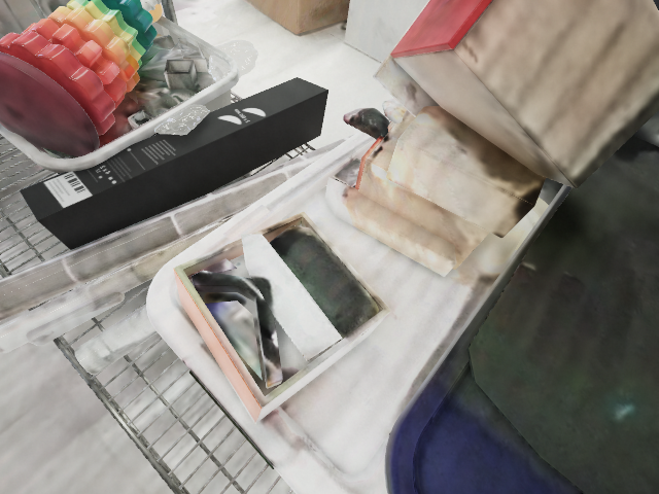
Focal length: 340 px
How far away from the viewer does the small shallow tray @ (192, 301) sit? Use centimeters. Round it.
26 centimeters

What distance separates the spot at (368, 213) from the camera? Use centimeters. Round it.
38 centimeters

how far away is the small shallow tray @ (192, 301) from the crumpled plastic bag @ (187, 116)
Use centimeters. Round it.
35 centimeters

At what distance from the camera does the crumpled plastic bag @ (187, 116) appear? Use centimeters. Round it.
50 centimeters

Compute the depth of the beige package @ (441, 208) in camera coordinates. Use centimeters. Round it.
33 centimeters

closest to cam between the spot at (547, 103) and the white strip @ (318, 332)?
the spot at (547, 103)

